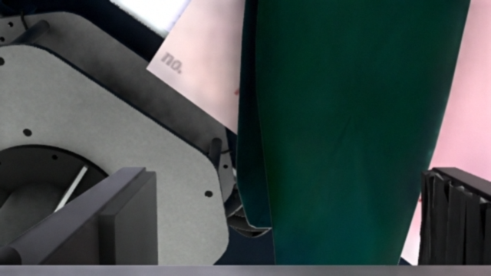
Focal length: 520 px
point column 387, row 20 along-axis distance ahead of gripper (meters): 0.05
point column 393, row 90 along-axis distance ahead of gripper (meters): 0.06
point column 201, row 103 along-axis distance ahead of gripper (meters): 0.09
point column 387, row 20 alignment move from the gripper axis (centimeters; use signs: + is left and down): -4, -6
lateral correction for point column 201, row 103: left
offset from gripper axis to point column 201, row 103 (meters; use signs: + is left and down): 0.03, -0.03
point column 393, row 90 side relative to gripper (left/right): right
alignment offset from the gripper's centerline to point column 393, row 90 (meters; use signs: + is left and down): -0.04, -0.03
